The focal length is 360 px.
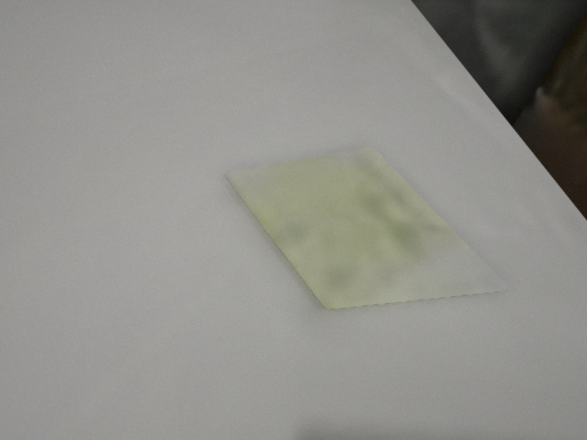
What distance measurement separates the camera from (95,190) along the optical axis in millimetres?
157

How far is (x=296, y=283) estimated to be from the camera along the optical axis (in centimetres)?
13.5

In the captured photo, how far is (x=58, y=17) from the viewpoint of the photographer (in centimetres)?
25.5

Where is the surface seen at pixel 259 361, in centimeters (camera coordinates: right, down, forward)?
(-1.1, 4.6, 11.7)

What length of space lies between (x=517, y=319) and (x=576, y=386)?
0.082 ft

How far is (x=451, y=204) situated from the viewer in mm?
165

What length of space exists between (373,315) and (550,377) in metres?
0.060

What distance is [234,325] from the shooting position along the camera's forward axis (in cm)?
12.4

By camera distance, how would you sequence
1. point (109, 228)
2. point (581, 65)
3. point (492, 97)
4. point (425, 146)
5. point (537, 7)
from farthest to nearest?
point (492, 97), point (537, 7), point (581, 65), point (425, 146), point (109, 228)

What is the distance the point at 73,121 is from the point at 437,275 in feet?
0.616

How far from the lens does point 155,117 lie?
192mm

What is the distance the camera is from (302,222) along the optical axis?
0.150 metres

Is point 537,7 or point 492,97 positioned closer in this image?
point 537,7

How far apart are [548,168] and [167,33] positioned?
608mm

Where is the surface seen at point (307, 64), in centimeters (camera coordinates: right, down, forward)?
(0.9, -10.1, 23.6)

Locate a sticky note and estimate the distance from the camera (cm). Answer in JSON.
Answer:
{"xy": [384, 244], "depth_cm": 14.6}

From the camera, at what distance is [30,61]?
0.218 metres

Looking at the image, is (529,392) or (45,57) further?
(45,57)
